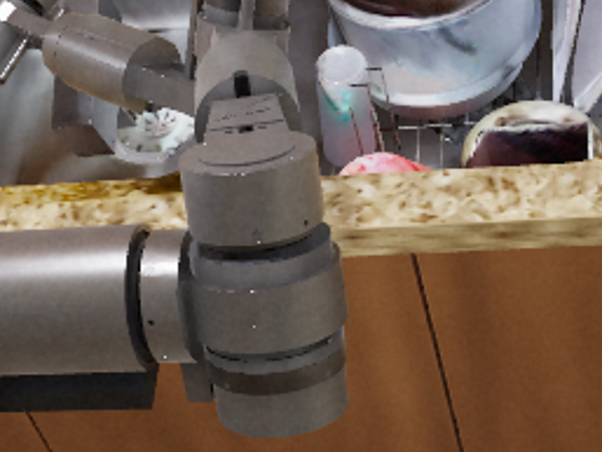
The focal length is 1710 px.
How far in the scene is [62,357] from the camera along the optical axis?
1.06 metres

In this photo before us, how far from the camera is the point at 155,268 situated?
1.04 metres

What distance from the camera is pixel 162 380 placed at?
5.817ft

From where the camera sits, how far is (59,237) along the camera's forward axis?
1.07m

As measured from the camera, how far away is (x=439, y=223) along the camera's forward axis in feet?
4.88

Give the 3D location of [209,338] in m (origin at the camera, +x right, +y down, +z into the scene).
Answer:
(-0.056, 0.068, 1.040)

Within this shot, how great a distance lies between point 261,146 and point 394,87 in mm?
778

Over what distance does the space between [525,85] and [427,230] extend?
0.44 meters

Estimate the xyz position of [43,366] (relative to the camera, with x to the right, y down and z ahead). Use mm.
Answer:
(-162, 88, 1069)

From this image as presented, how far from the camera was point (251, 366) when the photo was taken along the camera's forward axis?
1.03 metres

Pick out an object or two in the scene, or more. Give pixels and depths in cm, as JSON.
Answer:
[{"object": "small translucent cup", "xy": [340, 64], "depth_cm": 172.8}]

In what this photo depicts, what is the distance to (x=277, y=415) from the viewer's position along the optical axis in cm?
104.7

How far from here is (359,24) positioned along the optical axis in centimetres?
175.2

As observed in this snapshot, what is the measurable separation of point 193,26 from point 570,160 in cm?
39.1
